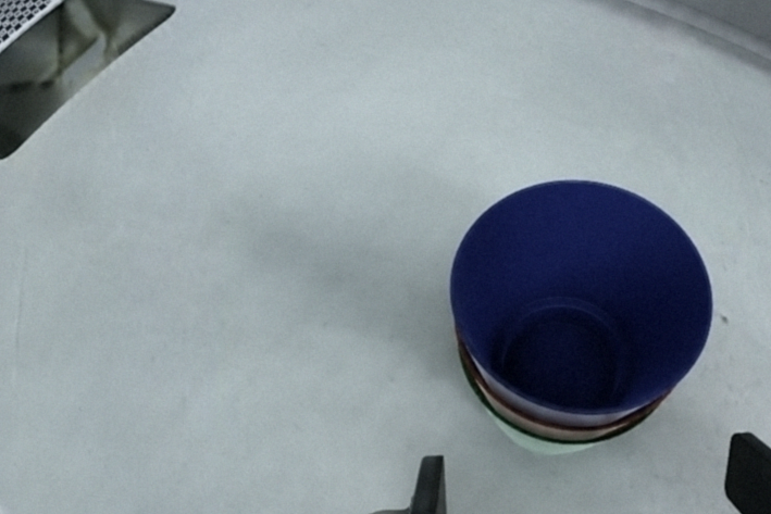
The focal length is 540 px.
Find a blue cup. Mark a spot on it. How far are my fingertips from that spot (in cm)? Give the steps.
Where the fingertips would meet: at (585, 458), depth ≈ 16.0 cm
Blue cup: at (554, 281), depth ≈ 21.0 cm
Forward = object depth − fingertip depth = 21.0 − 16.0 = 5.0 cm
Right of the fingertips ≈ -0.1 cm
Down from the fingertips ≈ -5.6 cm
Total distance = √(forward² + right² + down²) = √(5.0² + (-0.1)² + (-5.6)²) = 7.5 cm
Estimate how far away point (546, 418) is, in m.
0.153
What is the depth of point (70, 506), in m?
0.232
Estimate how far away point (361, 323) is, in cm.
27.6
